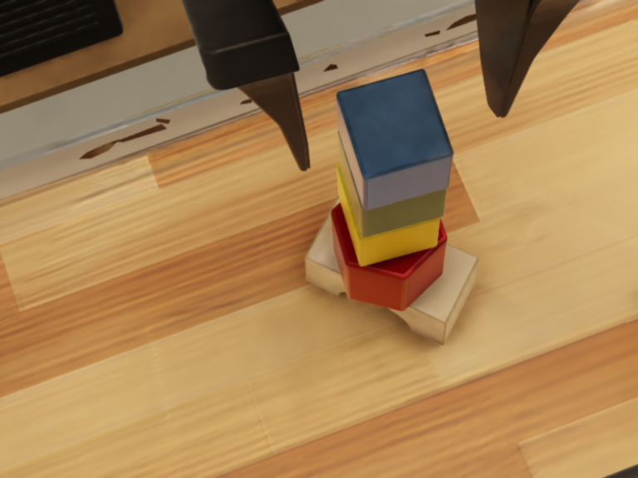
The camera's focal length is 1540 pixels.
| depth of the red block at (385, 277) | 547 millimeters |
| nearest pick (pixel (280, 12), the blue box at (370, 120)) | The blue box at (370, 120) |
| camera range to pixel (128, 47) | 1068 millimeters |
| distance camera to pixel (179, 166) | 637 millimeters |
